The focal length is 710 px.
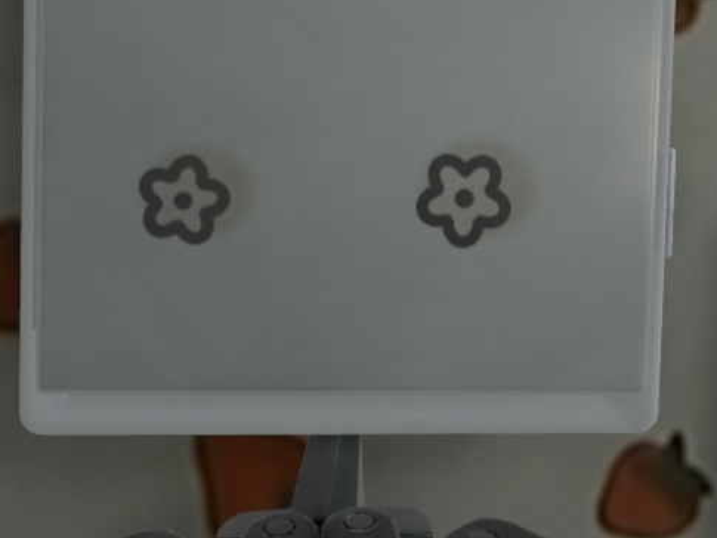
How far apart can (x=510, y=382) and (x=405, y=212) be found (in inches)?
1.65

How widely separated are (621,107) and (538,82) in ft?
0.061

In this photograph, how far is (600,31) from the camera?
142 mm

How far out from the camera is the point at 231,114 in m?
0.139

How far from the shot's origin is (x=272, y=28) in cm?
13.7

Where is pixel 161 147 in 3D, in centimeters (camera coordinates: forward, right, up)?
(13.9, -3.9, 2.4)

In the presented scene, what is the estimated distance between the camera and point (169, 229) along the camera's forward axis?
0.140 metres

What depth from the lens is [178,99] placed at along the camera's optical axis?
138mm

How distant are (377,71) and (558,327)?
2.55 inches

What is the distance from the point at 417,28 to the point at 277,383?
0.077m

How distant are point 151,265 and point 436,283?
57 mm

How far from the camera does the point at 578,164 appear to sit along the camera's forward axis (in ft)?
0.474

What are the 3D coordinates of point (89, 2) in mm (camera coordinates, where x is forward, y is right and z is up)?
(135, -52, 52)

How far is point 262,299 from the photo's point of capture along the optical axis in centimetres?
14.3

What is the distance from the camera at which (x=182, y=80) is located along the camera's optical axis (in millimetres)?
137

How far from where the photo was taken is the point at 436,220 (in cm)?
14.4

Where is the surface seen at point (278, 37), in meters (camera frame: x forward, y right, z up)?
(0.138, -0.016, 0.046)
